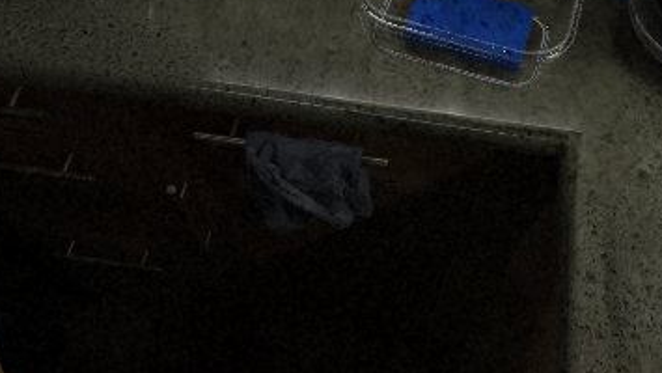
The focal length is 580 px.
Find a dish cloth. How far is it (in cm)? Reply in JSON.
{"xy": [316, 174], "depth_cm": 60.2}
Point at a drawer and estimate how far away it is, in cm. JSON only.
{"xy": [77, 200], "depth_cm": 84.4}
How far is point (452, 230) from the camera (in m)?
0.783
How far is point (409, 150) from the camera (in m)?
0.629
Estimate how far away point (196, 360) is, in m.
1.283
